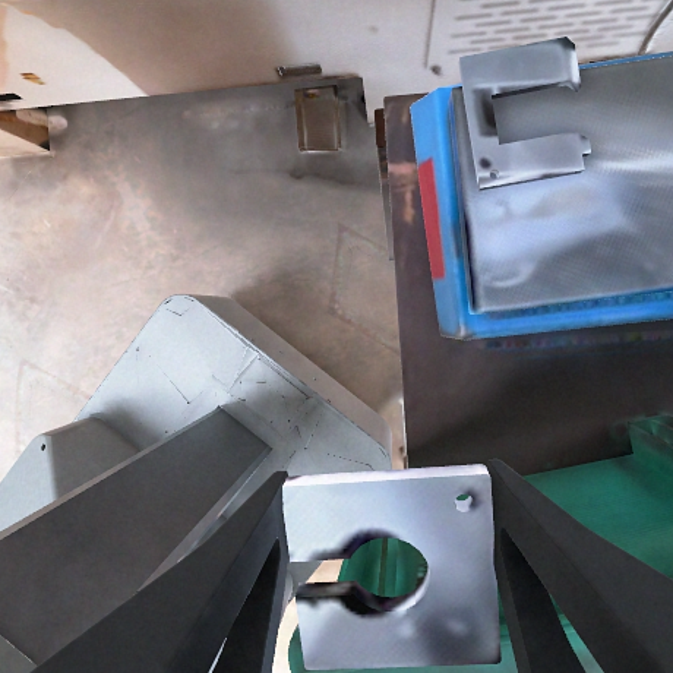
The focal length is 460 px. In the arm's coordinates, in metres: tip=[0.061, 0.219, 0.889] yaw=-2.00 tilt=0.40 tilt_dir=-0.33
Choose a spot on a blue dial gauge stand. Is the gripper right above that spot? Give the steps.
Blue dial gauge stand: at (640, 221)
Spot straight below the gripper: (391, 327)
Offset right in the picture ≈ 0.115 m
Offset up in the picture ≈ 0.079 m
Picture right, in the arm's axes = (cos(yaw), sin(yaw)) = (cos(-2.00), sin(-2.00)) = (-0.416, -0.909)
Picture up, in the arm's axes = (-sin(yaw), cos(yaw)) = (0.909, -0.416)
Move = offset right × picture right + offset up × picture up = 0.115 × (-0.416, -0.909) + 0.079 × (0.909, -0.416) = (0.024, -0.137) m
Goal = tip + move = (0.061, 0.219) + (0.024, -0.137) = (0.085, 0.082) m
Length of the move = √(0.024² + (-0.137)²) = 0.139 m
Lined up (within 0.02 m)? 0.139 ≥ 0.02, so no
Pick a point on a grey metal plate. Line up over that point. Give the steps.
Grey metal plate: at (543, 69)
Spot straight below the gripper: (391, 327)
Offset right in the picture ≈ 0.071 m
Offset up in the picture ≈ 0.147 m
Picture right, in the arm's axes = (cos(yaw), sin(yaw)) = (cos(-2.00), sin(-2.00)) = (-0.416, -0.909)
Picture up, in the arm's axes = (-sin(yaw), cos(yaw)) = (0.909, -0.416)
Move = offset right × picture right + offset up × picture up = 0.071 × (-0.416, -0.909) + 0.147 × (0.909, -0.416) = (0.104, -0.126) m
Goal = tip + move = (0.061, 0.219) + (0.104, -0.126) = (0.165, 0.093) m
Length of the move = √(0.104² + (-0.126)²) = 0.163 m
Lined up before the move (within 0.02 m)? 0.163 ≥ 0.02, so no
